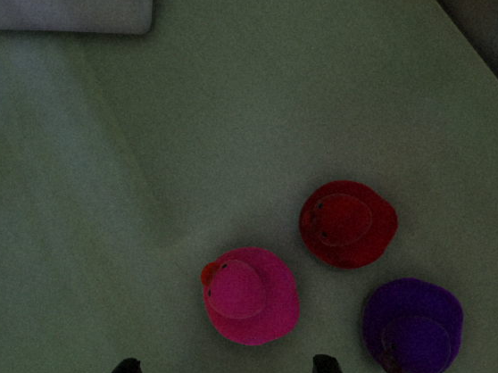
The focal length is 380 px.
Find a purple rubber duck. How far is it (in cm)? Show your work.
Position in the image: (426, 334)
Opposite edges: (361, 328), (462, 328)
Size in the image = 462 − 361 = 101 px
Physical size ≈ 5.0 cm
Distance from the camera = focal length × physical size / size in the image = 380 × 5.0 / 101 = 18.8 cm
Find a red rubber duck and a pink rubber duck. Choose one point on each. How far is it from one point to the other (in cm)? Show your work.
Red rubber duck: at (353, 227), depth ≈ 18.1 cm
Pink rubber duck: at (238, 278), depth ≈ 17.5 cm
Gap across the image ≈ 5.8 cm
Depth gap = 18.1 − 17.5 = 0.6 cm
Straight-line distance = √(gap across the image² + depth gap²) = √(5.8² + 0.6²) = 5.8 cm
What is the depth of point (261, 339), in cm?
19.6
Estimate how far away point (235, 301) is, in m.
0.171
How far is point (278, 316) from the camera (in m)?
0.193
